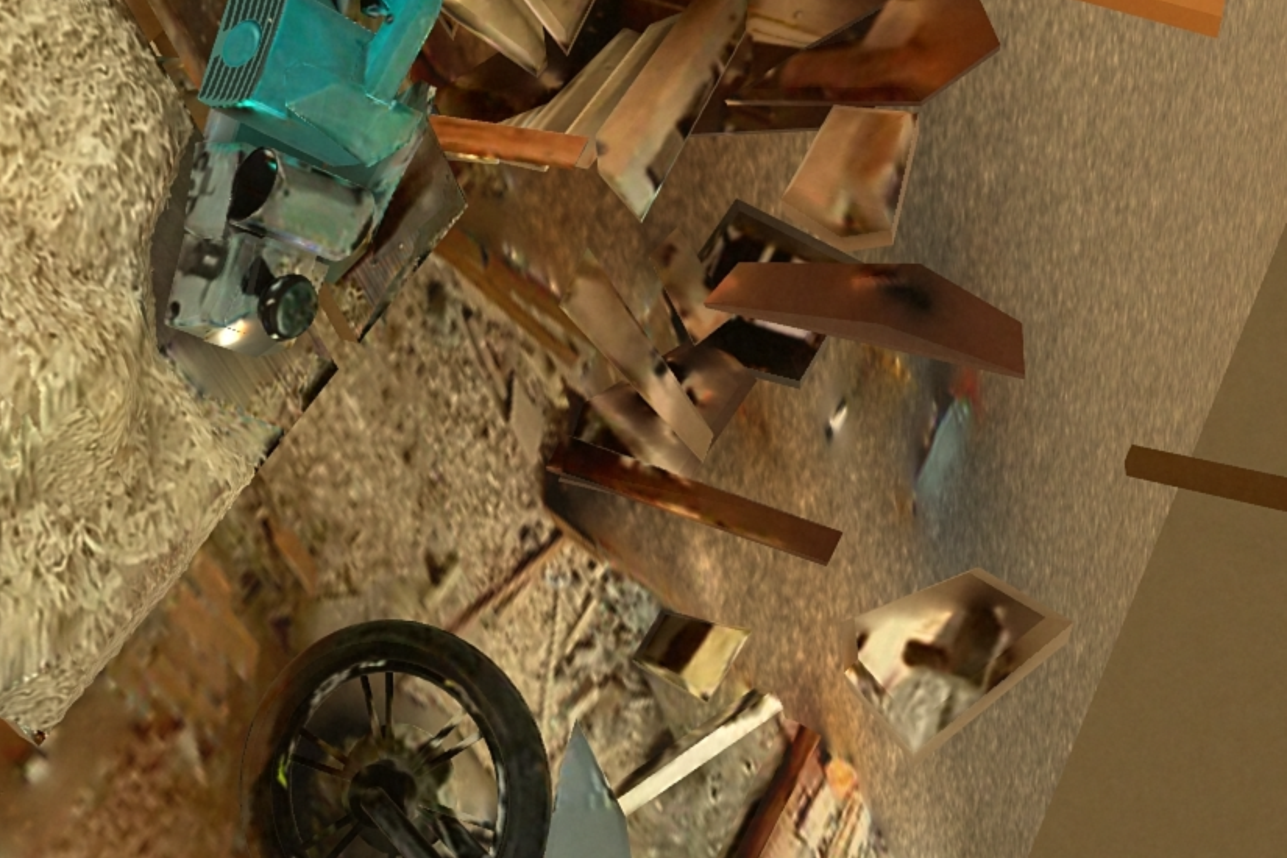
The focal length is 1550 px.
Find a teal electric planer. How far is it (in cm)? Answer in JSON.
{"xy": [270, 119], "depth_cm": 105.5}
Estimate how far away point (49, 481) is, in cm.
103.9
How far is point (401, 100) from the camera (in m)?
1.138
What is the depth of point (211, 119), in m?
1.133
